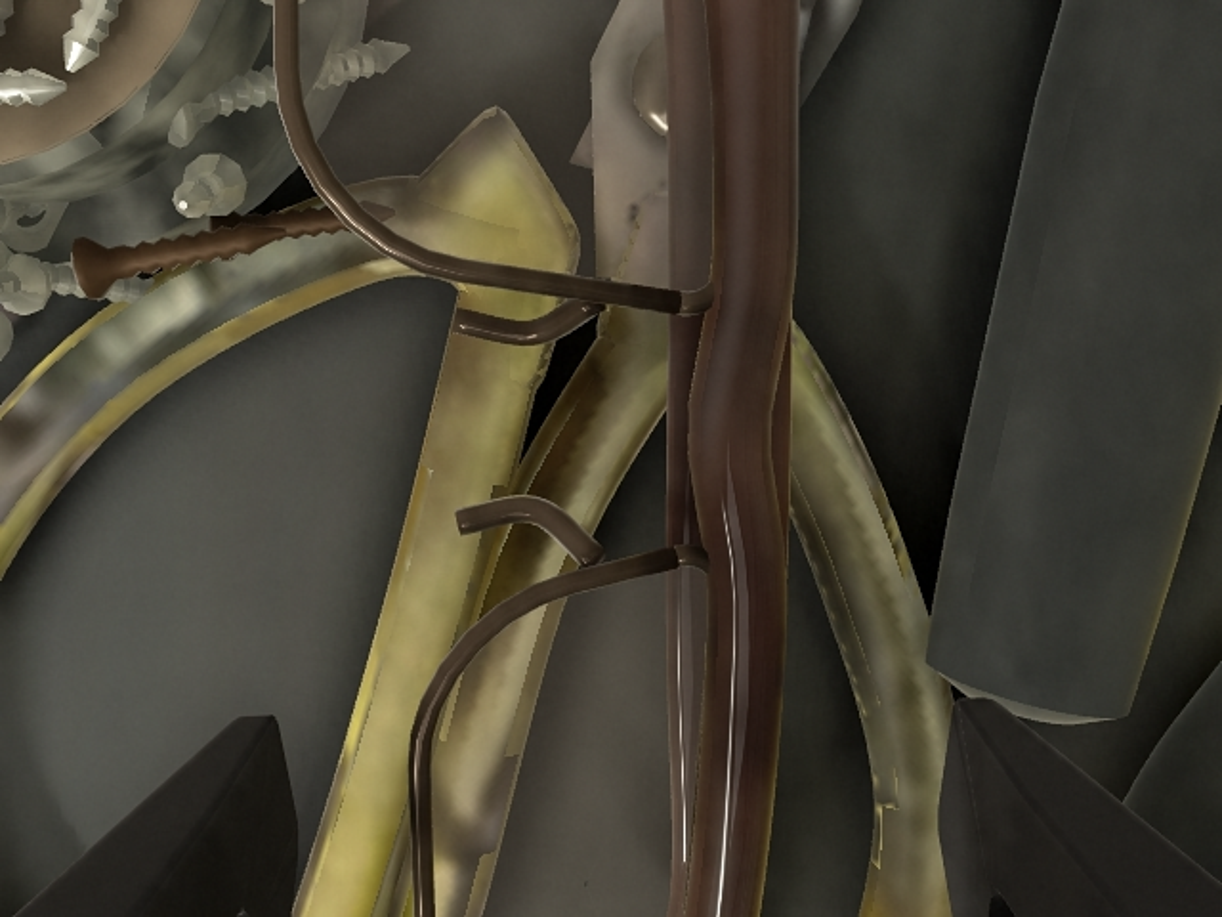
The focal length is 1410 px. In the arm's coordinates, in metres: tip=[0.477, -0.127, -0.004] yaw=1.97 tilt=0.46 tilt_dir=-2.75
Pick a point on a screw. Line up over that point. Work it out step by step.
Screw: at (48, 88)
Spot straight below the gripper: (612, 671)
Offset right in the image ~ -0.041 m
Offset up in the image ~ 0.053 m
Image right, in the arm's axes = (cos(yaw), sin(yaw)) = (cos(1.97), sin(1.97)) = (-0.389, 0.921)
Image up, in the arm's axes = (-sin(yaw), cos(yaw)) = (-0.921, -0.389)
Move = offset right * image right + offset up * image up = -0.041 * (-0.389, 0.921) + 0.053 * (-0.921, -0.389) = (-0.033, -0.058) m
Goal = tip + move = (0.477, -0.127) + (-0.033, -0.058) = (0.444, -0.185) m
Distance to move = sqrt((-0.033)**2 + (-0.058)**2) = 0.067 m
Lined up already (within 0.02 m)? 0.067 >= 0.02, so no
